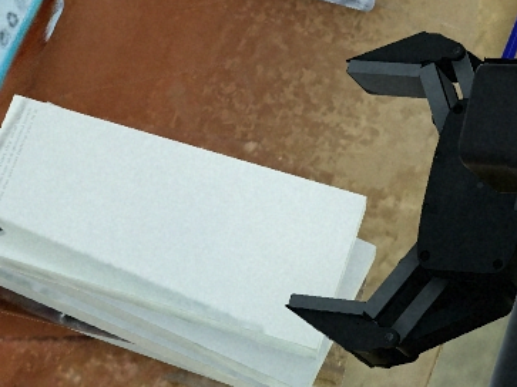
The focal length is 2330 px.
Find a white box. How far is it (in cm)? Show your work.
Location: (285, 229)
Endpoints: (142, 308), (190, 145)
Size in the image = √((190 - 142)² + (308 - 145)²) = 170 px
True size ≈ 8.6 cm
Depth = focal length · true size / size in the image = 2330 · 8.6 / 170 = 117.9 cm
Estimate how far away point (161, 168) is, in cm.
114.4
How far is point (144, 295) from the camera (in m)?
1.11
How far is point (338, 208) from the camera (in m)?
1.14
